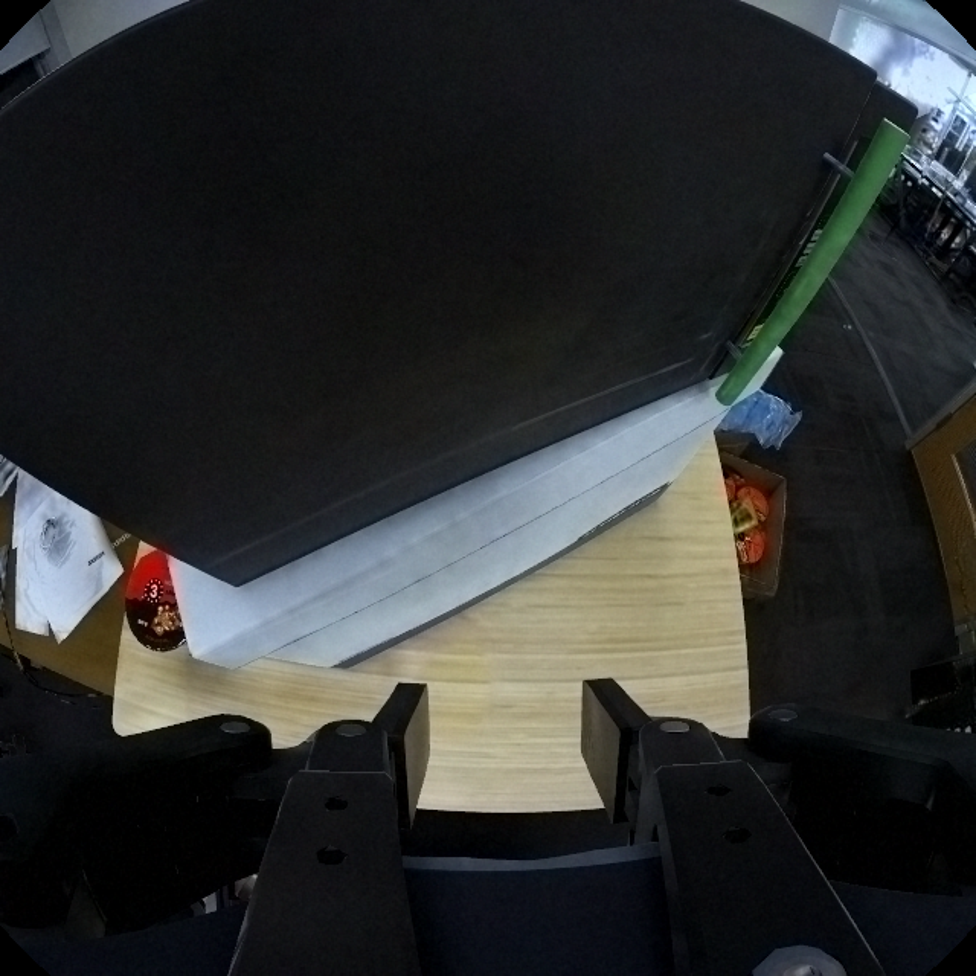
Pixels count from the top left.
Q1. What side-to-side motion aligns the claw with pixel x=464, y=465?
A1. 17 millimeters left

Q2. Where is pixel x=475, y=410 left-right relative to the gripper fingers, and how far?
A2. 10 millimeters left

Q3. What's the left-right separation from the fingertips to pixel x=217, y=651?
A3. 169 millimeters left

